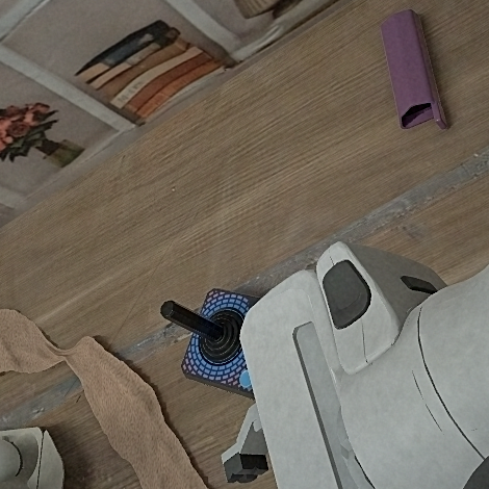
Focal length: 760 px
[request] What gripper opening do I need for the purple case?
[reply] It's about 37 millimeters across.
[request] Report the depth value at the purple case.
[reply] Depth: 650 millimeters.
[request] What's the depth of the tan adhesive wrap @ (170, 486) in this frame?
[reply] I'd say 656 millimeters.
